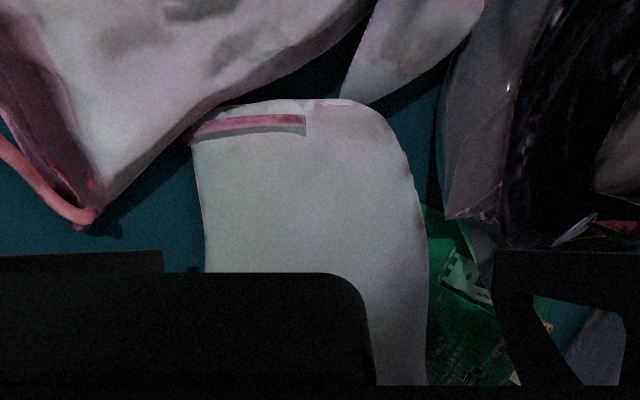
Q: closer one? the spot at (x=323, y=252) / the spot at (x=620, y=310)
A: The spot at (x=620, y=310)
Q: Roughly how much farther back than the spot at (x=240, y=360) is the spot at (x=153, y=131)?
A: 3.9 inches
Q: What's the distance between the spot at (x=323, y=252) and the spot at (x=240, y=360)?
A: 4.8 inches
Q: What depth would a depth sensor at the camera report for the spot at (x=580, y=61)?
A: 7.4 inches
